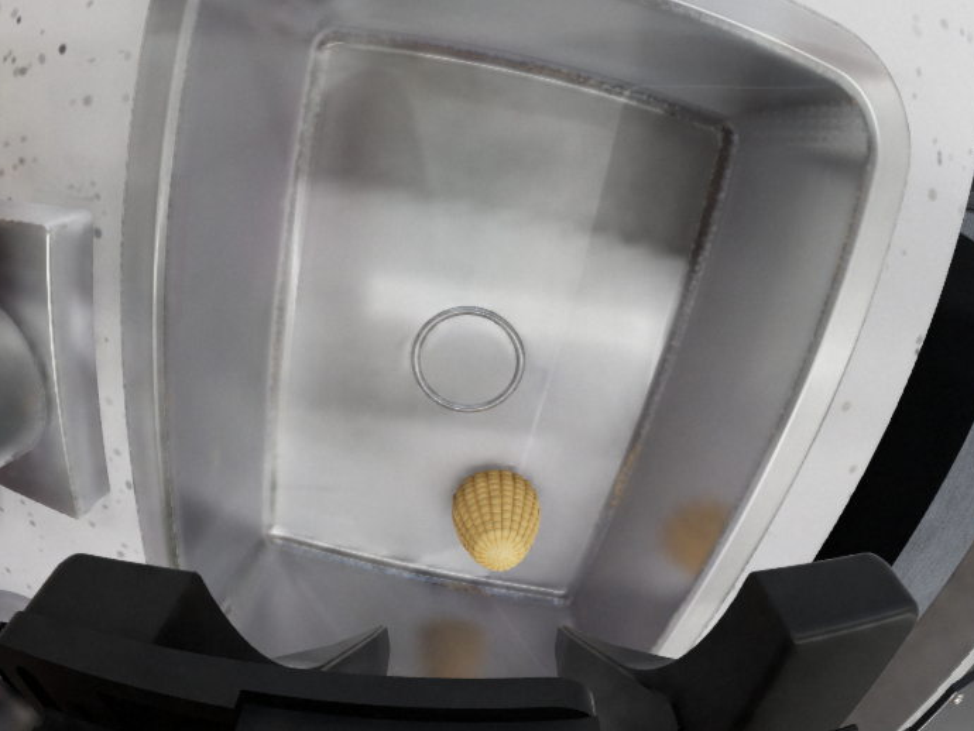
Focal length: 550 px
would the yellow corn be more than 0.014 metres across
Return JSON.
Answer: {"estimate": true}
